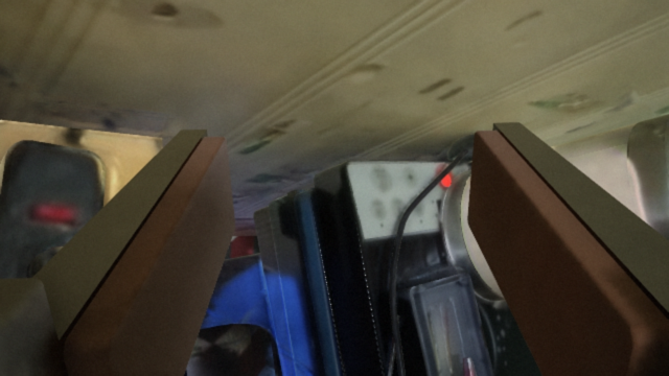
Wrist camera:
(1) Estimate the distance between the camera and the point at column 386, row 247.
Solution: ~55.5 centimetres
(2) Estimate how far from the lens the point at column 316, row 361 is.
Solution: ~59.2 centimetres
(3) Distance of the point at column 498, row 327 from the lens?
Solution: ~63.7 centimetres
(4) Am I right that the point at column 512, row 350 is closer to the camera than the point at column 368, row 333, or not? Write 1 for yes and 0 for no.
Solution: 0
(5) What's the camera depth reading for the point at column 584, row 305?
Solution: ~4.5 centimetres
